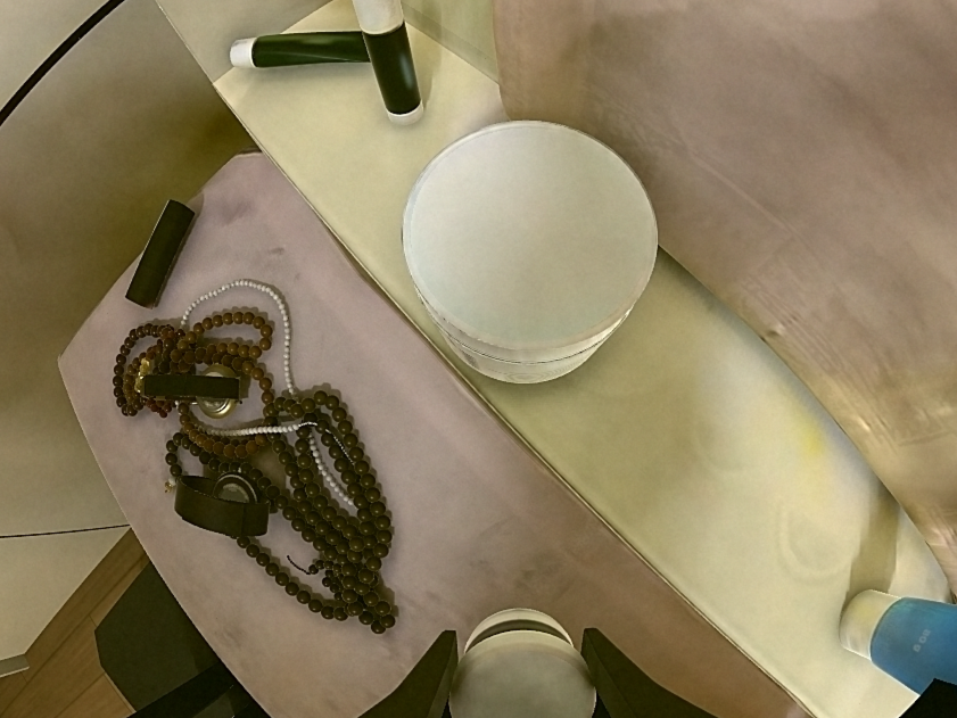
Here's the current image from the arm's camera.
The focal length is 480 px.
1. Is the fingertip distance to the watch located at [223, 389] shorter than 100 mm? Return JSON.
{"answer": false}
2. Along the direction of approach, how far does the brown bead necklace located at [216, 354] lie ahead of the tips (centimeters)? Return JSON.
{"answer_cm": 15.8}
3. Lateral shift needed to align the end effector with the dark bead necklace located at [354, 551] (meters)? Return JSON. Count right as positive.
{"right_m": -0.081}
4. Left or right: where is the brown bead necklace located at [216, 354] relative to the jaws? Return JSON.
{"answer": "left"}
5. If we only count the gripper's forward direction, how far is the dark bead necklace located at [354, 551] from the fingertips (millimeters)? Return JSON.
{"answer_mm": 116}
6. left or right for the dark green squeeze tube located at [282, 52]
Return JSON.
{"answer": "left"}
